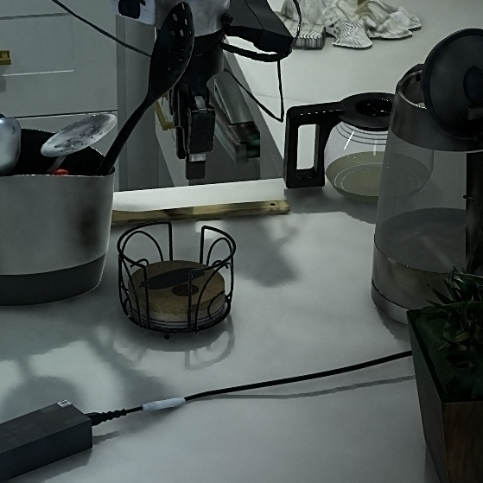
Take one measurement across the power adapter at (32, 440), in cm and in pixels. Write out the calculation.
Physical size ≈ 5.5 cm
Endpoints: (23, 415), (42, 467)
Size in pixels = sqrt((42 - 23)^2 + (467 - 415)^2) = 55 px
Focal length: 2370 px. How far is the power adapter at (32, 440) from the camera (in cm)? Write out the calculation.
Depth = focal length * physical size / size in pixels = 2370 * 5.5 / 55 = 237.0 cm
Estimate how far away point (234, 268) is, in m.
2.59
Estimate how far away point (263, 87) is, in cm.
302.4
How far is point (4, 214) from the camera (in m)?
2.47
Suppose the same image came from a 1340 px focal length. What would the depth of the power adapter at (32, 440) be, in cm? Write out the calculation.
Depth = focal length * physical size / size in pixels = 1340 * 5.5 / 55 = 134.0 cm
